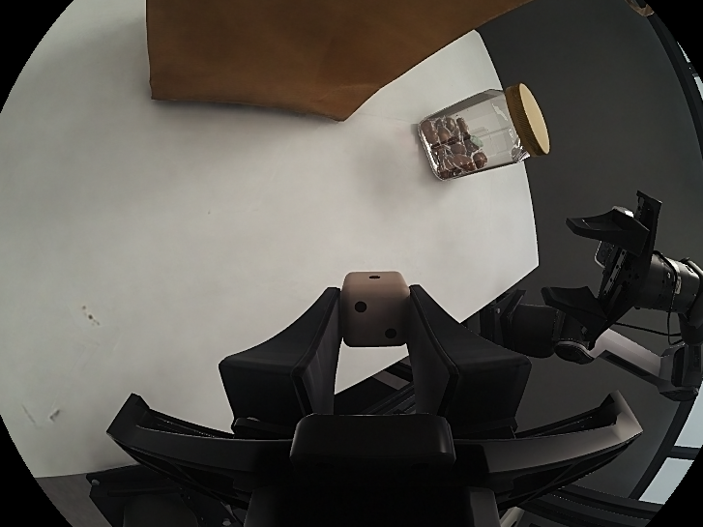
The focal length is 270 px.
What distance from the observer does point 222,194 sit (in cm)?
20.6

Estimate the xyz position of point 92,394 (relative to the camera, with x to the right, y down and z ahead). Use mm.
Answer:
(-224, 111, 133)

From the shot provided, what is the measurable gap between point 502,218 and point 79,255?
61.8cm

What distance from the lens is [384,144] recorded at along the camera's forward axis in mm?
302

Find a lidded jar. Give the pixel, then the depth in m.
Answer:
(458, 134), 0.285 m

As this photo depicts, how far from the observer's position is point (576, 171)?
2.690 ft

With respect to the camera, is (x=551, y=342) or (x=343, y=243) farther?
(x=551, y=342)

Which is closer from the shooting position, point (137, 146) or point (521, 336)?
point (137, 146)

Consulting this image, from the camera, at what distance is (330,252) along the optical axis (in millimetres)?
263

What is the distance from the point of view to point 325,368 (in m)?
0.083

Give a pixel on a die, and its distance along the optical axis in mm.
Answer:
[373, 320], 112 mm

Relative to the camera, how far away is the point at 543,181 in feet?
3.178

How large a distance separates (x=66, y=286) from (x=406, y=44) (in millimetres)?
326

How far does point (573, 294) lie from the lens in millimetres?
199

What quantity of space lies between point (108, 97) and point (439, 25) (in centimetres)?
28.0

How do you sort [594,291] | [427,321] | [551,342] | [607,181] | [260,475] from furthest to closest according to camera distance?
1. [594,291]
2. [607,181]
3. [551,342]
4. [427,321]
5. [260,475]

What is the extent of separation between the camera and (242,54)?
0.139 metres

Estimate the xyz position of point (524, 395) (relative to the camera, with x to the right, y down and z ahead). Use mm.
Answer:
(1021, 788, 1219)

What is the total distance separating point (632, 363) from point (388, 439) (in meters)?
0.536
